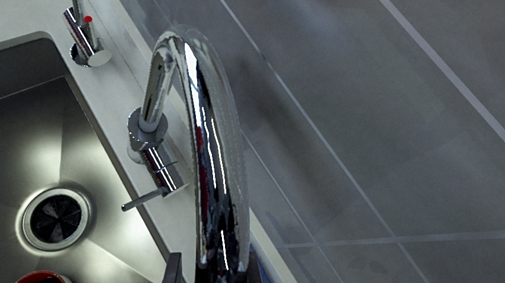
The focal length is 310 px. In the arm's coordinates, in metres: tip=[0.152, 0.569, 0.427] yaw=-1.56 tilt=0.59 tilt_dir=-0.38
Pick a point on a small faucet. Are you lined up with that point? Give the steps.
Small faucet: at (85, 29)
Going straight down, the gripper lands at: (150, 257)
Error right in the picture: about -0.144 m
Error up in the picture: about 0.324 m
Picture right, in the arm's axes = (cos(yaw), sin(yaw)) = (cos(-1.56), sin(-1.56)) = (0.011, -1.000)
Picture up, in the arm's axes = (-sin(yaw), cos(yaw)) = (1.000, 0.011)
Move = error right * picture right + error up * picture up = -0.144 * (0.011, -1.000) + 0.324 * (1.000, 0.011) = (0.322, 0.148) m
New position = tip + move = (0.152, 0.569) + (0.322, 0.148) = (0.474, 0.717) m
Distance to move = sqrt(0.322^2 + 0.148^2) = 0.354 m
Lined up (within 0.02 m)? 0.354 >= 0.02, so no
